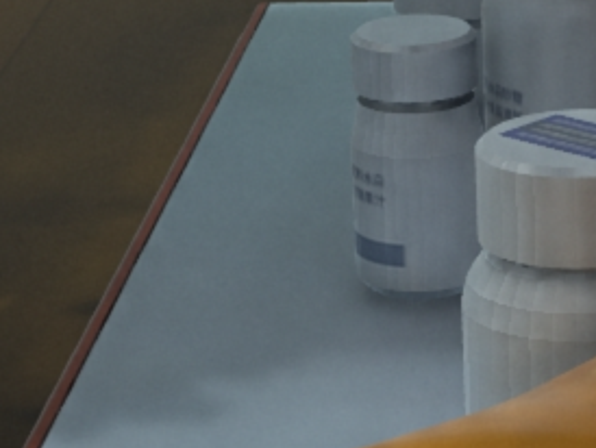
Q1. I want to know how far the point at (405, 120) is from the point at (88, 240). (in mm) Answer in JSON.
A1. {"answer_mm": 617}

Q2. which is nearer, the point at (88, 240) or the point at (440, 146)
Answer in JSON.
A2. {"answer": "point at (440, 146)"}

Q3. Estimate the camera's range to the point at (205, 88). (in mm) Answer in JSON.
A3. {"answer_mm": 1602}

Q4. How far does the camera sit from the point at (414, 101), in mm? Answer in JSON.
A4. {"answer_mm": 797}

Q5. Depth estimate for the point at (405, 120), please. (in mm) Answer in JSON.
A5. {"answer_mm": 800}

